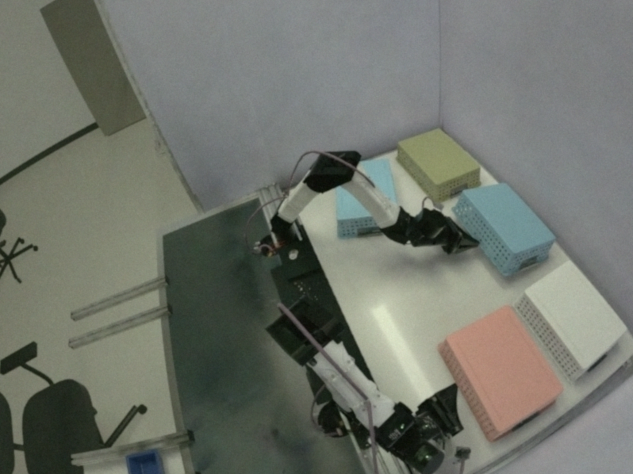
Question: How far into the scene is the white container @ [569, 289], counting from the camera?
Answer: 0.796 m

Question: depth from camera for the green container @ [445, 157]
Answer: 1.209 m

Question: What is the distance between the camera and the blue container @ [521, 234]?
Answer: 0.913 m

Question: Let me know the depth of the small blue bin @ [142, 470].
Answer: 0.792 m

